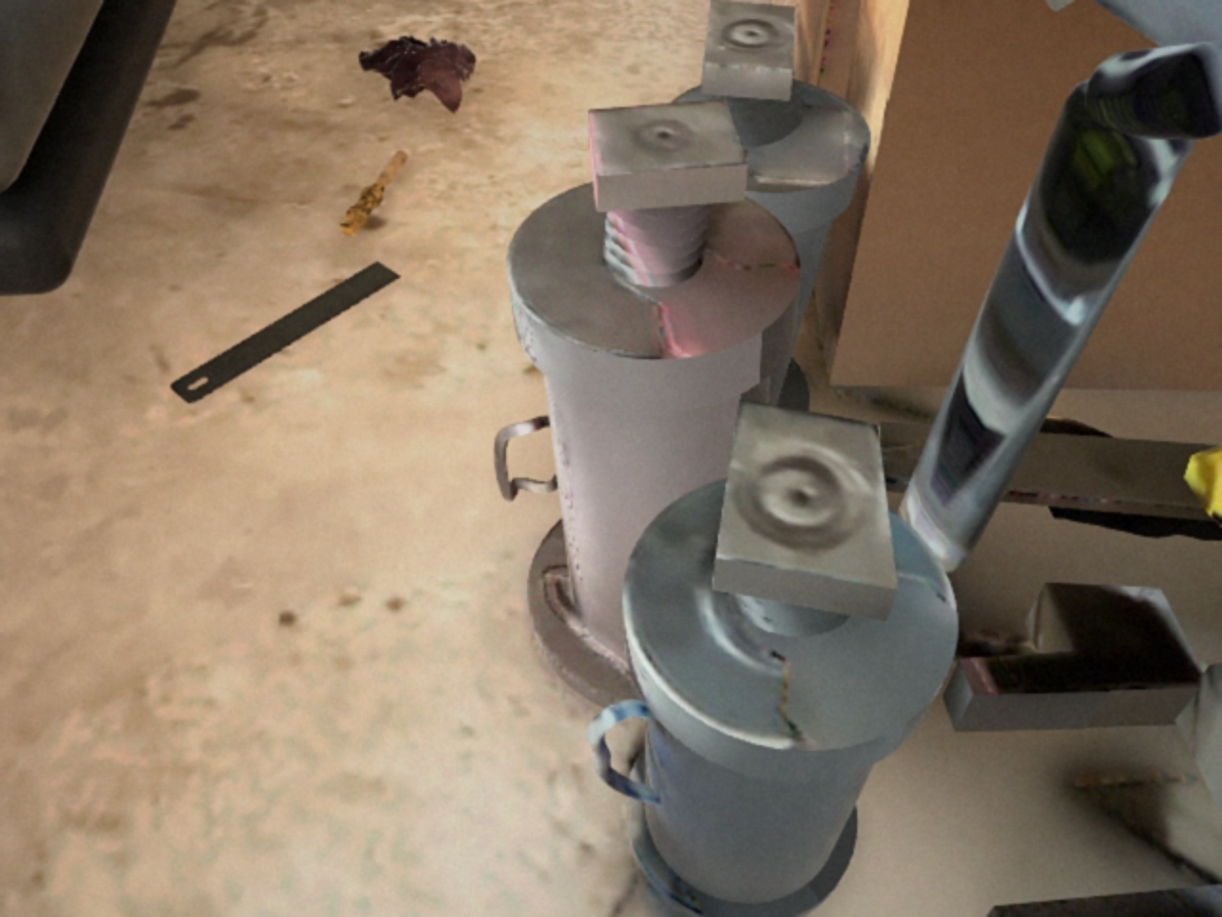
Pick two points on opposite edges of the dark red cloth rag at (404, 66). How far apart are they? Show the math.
Actual span ≈ 10.2 cm
Edges: (358, 56), (465, 80)
Apparent span = sqrt((465 - 358)^2 + (80 - 56)^2) = 110 px
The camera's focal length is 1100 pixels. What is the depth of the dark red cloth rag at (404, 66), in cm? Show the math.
Depth = focal length * actual span / apparent span = 1100 * 10.2 / 110 = 102.0 cm
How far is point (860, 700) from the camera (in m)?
0.344
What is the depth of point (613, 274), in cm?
47.1
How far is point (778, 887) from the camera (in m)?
0.496
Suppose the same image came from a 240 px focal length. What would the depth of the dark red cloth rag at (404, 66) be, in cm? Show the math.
Depth = focal length * actual span / apparent span = 240 * 10.2 / 110 = 22.3 cm
